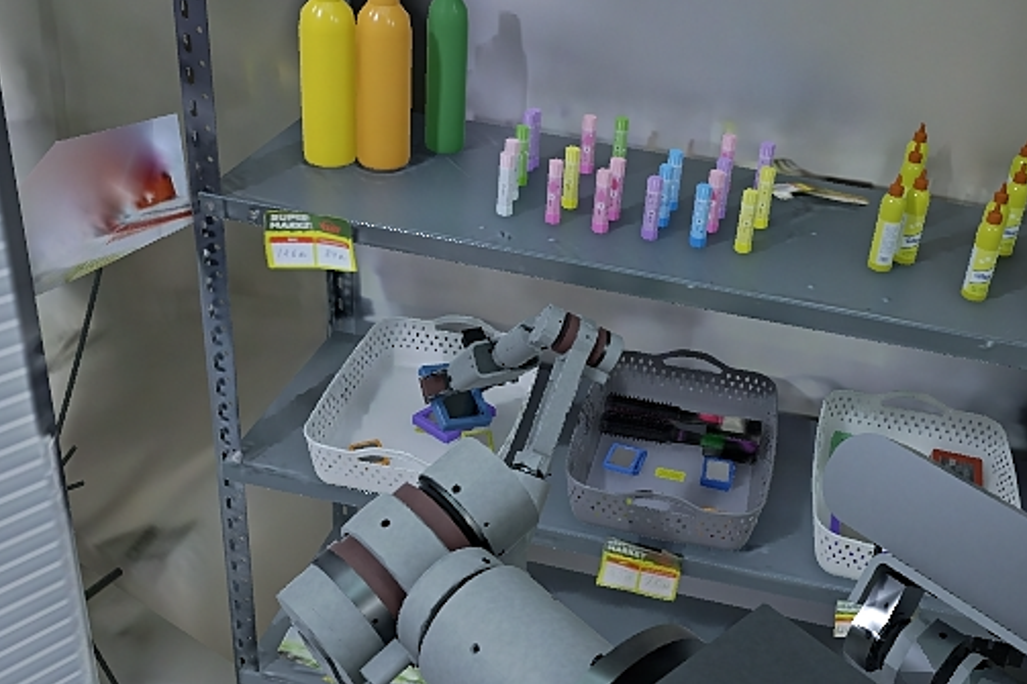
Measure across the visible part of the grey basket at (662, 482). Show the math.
Actual span ≈ 27.4 cm
Opposite edges: (576, 424), (773, 464)
Span in the image = √((773 − 576)² + (464 − 424)²) = 201 px
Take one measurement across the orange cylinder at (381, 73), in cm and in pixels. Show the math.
Actual span ≈ 6.6 cm
Opposite edges: (355, 73), (410, 73)
Span in the image = 410 − 355 = 55 px
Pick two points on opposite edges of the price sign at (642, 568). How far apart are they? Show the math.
Actual span ≈ 10.3 cm
Opposite edges: (600, 559), (679, 577)
Span in the image = √((679 − 600)² + (577 − 559)²) = 81 px
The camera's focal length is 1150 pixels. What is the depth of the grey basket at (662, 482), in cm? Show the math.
Depth = focal length × actual span ÷ span in the image = 1150 × 27.4 ÷ 201 = 156.8 cm
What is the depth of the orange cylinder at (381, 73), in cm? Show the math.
Depth = focal length × actual span ÷ span in the image = 1150 × 6.6 ÷ 55 = 138.0 cm
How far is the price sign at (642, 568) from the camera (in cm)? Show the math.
Depth = focal length × actual span ÷ span in the image = 1150 × 10.3 ÷ 81 = 146.2 cm
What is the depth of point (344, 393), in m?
1.616
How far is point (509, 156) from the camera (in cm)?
133.3
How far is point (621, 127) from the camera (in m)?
1.476
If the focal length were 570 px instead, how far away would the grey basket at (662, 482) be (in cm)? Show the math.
Depth = focal length × actual span ÷ span in the image = 570 × 27.4 ÷ 201 = 77.7 cm
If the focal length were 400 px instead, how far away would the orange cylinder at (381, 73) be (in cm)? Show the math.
Depth = focal length × actual span ÷ span in the image = 400 × 6.6 ÷ 55 = 48.0 cm
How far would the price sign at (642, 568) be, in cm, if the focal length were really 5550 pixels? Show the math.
Depth = focal length × actual span ÷ span in the image = 5550 × 10.3 ÷ 81 = 705.7 cm
